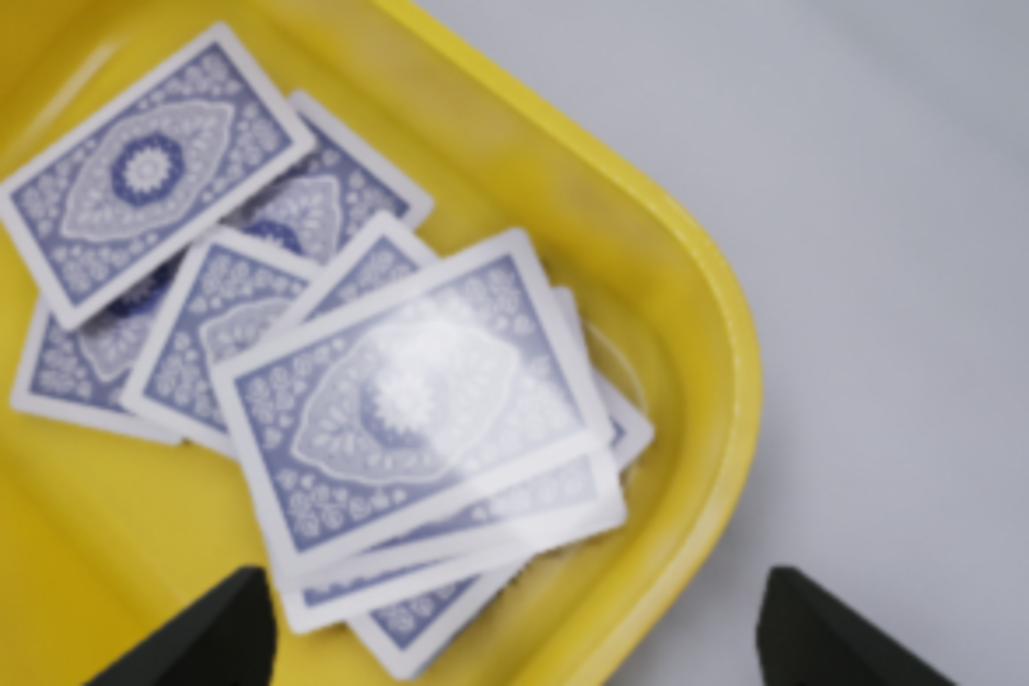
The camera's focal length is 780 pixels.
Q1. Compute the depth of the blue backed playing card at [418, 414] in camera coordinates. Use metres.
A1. 0.188 metres.

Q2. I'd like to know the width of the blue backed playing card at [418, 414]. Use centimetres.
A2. Probably around 5.7 centimetres.

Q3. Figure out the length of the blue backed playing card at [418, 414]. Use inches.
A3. My estimate is 3.4 inches.

